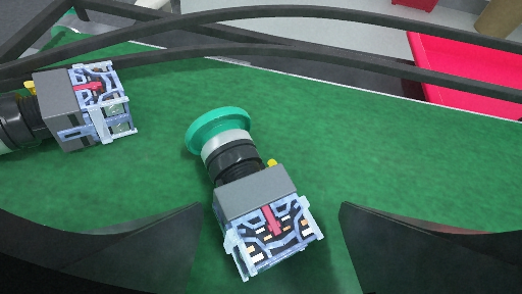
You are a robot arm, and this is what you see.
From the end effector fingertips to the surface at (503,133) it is 211 millimetres.
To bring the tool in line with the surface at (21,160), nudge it left.
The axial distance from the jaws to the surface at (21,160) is 26 millimetres.
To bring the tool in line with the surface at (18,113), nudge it left.
